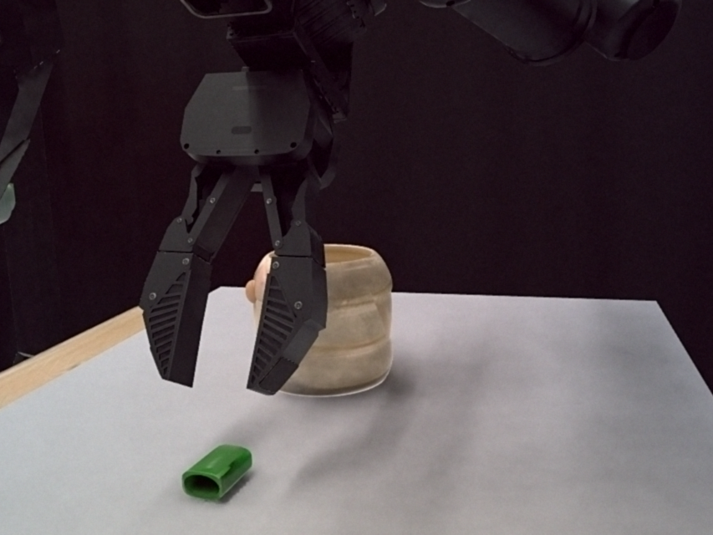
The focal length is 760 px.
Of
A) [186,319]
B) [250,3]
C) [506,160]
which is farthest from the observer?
[506,160]

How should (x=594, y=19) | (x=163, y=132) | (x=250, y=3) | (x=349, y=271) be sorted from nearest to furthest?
(x=250, y=3), (x=349, y=271), (x=594, y=19), (x=163, y=132)

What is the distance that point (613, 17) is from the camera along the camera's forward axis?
633 mm

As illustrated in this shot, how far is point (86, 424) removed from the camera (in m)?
0.516

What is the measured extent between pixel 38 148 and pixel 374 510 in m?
1.399

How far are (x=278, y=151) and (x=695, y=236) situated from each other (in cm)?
127.0

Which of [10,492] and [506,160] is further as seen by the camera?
[506,160]

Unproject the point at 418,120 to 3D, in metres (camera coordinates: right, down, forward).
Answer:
(0.128, -0.304, 1.580)

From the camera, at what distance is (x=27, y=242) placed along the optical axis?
1564 millimetres

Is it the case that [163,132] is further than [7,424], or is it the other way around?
[163,132]

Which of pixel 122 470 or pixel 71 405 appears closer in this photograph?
pixel 122 470

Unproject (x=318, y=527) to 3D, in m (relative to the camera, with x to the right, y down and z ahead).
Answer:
(-0.019, 0.130, 0.380)

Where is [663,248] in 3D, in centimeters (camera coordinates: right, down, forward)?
(60.1, -3.7, 149.9)

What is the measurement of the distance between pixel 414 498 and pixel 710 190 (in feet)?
4.193

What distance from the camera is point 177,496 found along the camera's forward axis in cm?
41.4

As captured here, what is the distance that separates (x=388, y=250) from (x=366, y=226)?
72mm

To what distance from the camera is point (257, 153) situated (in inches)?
16.98

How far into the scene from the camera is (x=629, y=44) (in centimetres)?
64.3

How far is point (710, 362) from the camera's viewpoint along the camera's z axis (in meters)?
1.544

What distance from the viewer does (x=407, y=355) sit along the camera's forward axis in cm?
64.6

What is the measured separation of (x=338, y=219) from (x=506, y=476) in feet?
3.973

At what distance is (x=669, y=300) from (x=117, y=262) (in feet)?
3.962

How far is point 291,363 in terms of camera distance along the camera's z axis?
417 millimetres
